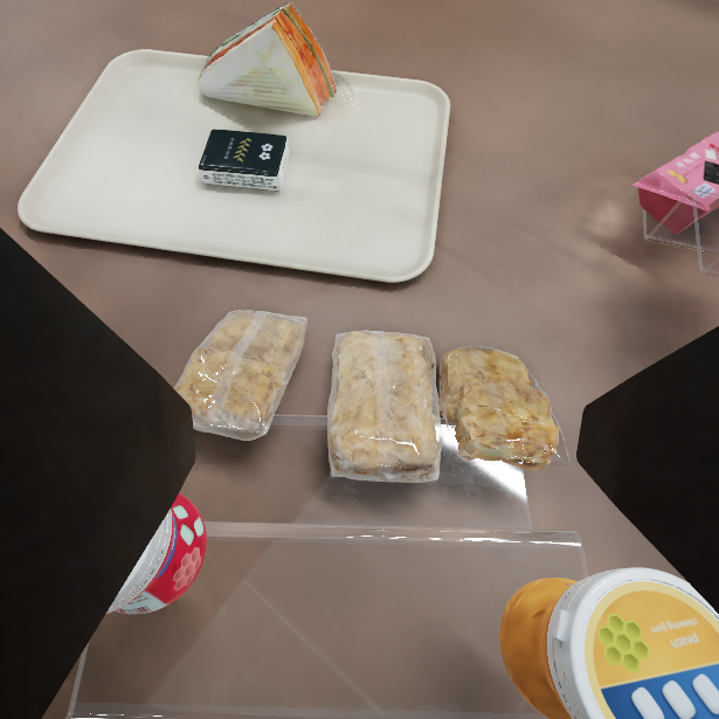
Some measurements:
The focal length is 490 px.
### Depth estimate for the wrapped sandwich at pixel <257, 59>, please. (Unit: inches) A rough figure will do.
17 inches

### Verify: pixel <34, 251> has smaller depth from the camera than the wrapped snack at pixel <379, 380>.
no

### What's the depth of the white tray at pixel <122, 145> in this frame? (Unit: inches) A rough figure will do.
19 inches

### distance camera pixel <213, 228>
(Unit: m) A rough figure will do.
0.43 metres

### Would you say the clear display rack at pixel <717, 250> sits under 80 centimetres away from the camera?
yes

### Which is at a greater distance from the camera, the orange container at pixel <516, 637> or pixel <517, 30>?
pixel <517, 30>

